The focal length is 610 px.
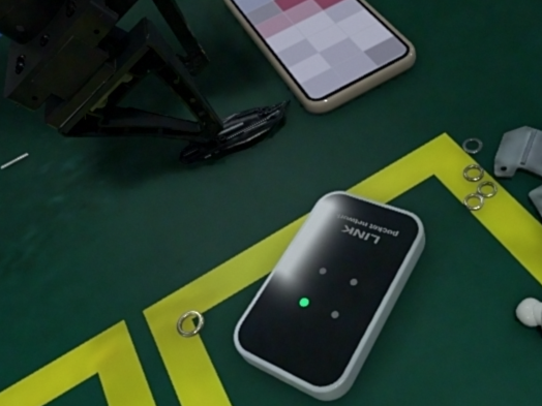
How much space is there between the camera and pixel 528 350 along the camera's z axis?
258mm

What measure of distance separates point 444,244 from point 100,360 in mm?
183

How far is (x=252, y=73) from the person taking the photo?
0.426 metres

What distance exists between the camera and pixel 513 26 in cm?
38.1

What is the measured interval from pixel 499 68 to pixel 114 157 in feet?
0.830

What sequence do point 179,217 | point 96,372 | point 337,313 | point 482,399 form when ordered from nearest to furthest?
point 482,399 < point 337,313 < point 96,372 < point 179,217

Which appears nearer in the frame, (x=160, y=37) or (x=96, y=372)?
(x=160, y=37)

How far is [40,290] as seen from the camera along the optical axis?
36.2 centimetres

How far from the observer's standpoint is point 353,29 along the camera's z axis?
40.7 centimetres

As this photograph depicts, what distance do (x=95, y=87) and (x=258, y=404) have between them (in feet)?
0.530

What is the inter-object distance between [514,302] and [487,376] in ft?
0.125

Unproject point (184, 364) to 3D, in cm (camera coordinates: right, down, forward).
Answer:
(-4.1, 7.9, 30.6)

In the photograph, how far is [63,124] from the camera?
297 millimetres

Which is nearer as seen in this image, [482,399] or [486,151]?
[482,399]

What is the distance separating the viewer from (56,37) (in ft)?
0.883

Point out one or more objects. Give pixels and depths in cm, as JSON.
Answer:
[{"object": "metal bracket", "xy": [517, 151], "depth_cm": 31.7}, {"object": "smartphone", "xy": [332, 29], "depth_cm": 41.4}]

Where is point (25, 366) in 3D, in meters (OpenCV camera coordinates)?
(-0.126, 0.084, 0.333)

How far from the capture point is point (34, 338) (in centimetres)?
34.2
